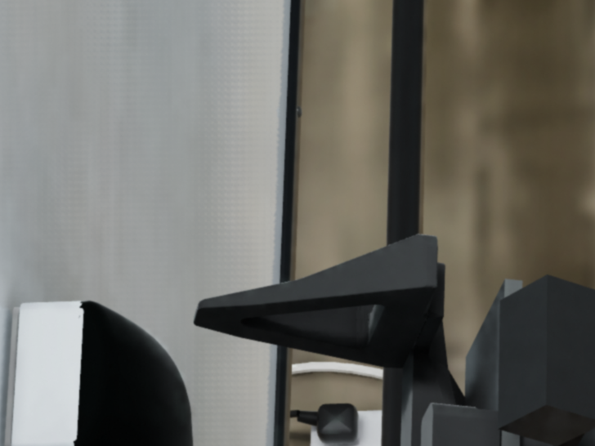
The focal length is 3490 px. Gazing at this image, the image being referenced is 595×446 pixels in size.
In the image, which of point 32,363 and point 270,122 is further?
point 270,122

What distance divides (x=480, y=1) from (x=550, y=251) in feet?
0.715

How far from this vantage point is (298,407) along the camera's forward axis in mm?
2496

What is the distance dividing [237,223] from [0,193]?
0.431 m

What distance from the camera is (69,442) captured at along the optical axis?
3.440ft

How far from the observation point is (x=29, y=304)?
1.070m

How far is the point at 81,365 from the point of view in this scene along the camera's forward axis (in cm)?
105.8

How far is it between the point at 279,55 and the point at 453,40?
0.992 meters

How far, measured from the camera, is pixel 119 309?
123.8cm

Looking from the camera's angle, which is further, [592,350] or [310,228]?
[310,228]

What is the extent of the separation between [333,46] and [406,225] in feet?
1.811

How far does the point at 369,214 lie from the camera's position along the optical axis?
8.383 feet

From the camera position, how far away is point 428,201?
2.552 m

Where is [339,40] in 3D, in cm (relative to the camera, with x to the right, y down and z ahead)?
(3.2, -13.7, 262.4)

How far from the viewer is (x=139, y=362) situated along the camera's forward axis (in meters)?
1.071

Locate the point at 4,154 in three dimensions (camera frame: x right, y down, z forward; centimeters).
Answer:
(-9.0, -2.1, 107.2)

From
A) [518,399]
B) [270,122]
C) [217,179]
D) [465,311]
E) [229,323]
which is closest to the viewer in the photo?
[518,399]

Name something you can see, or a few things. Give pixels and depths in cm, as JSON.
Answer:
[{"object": "black plug", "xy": [328, 421], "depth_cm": 243.0}, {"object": "black board eraser", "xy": [111, 389], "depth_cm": 105.6}]
